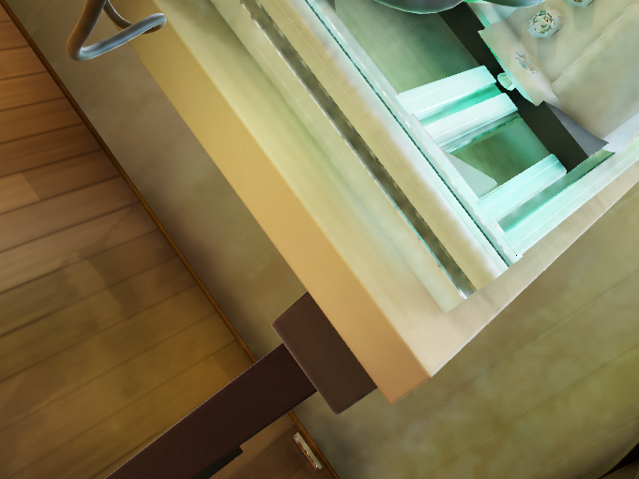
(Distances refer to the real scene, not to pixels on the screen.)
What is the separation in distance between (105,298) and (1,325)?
197 millimetres

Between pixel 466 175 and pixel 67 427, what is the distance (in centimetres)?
96.3

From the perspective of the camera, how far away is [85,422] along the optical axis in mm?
1413

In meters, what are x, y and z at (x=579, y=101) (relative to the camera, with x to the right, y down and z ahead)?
(0.166, -0.089, 0.674)

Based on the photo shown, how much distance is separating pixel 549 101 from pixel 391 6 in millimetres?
133

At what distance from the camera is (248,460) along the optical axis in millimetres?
1579

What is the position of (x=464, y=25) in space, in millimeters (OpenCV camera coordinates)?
(94, -139, 677)

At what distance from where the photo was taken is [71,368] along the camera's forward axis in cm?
145.0

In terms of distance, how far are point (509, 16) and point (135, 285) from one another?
1.05 m

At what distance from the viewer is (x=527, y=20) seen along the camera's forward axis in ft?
2.23

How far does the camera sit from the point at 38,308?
147.2cm

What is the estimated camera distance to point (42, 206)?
62.71 inches

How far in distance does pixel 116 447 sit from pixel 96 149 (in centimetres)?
56.0

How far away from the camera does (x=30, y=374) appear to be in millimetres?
1396

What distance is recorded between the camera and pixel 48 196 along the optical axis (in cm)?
161.4

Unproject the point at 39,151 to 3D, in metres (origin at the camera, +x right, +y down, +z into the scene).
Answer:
(-0.450, -0.142, 1.659)

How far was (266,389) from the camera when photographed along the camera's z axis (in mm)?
899
